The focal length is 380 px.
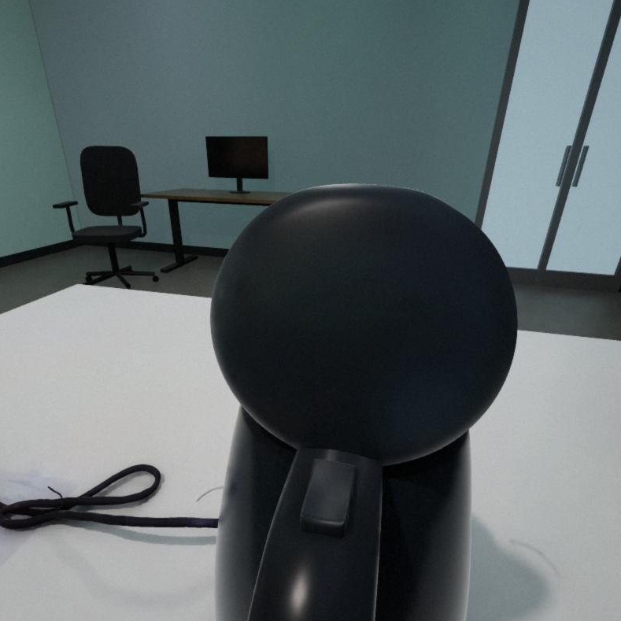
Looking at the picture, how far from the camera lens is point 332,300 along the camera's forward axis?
0.419ft

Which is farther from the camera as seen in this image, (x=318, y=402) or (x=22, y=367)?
(x=22, y=367)

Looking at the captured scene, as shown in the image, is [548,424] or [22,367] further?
[22,367]

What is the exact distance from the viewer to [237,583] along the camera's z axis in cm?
17.4

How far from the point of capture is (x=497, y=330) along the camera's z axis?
0.13 metres

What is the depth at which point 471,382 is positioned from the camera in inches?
5.06

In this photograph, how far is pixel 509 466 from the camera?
42.8cm

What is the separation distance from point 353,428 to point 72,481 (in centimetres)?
39.3

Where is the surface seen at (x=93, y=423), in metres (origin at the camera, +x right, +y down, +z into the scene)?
(-0.281, 0.148, 0.472)

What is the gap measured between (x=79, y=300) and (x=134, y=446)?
1.914ft

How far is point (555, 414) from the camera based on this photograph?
20.49 inches

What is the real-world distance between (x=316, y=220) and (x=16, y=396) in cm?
59.7

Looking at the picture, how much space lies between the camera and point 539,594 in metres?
0.30

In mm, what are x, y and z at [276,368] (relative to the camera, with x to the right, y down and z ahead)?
(-13, 22, 137)

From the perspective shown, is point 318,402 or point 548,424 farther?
point 548,424

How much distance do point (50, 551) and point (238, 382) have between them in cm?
31.9

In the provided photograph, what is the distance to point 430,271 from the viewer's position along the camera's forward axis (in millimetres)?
123
